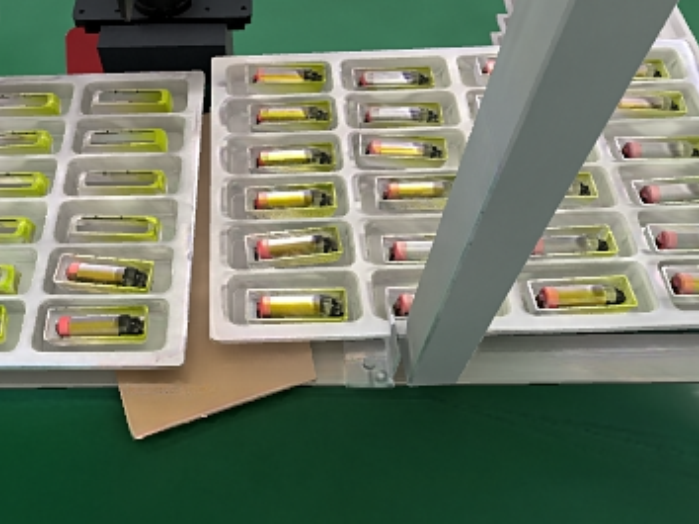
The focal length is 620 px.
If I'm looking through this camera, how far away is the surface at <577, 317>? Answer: That's 490 mm.
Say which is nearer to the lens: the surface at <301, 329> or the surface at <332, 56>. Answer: The surface at <301, 329> is closer to the camera.
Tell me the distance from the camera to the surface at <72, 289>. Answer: It's 472 mm away.
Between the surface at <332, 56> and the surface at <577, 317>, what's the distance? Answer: roughly 342 mm
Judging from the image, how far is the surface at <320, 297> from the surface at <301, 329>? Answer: About 31 mm, straight-line.
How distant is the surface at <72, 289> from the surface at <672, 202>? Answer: I'd say 499 mm.
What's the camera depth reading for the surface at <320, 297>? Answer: Roughly 473 mm from the viewpoint.
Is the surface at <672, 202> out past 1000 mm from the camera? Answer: no
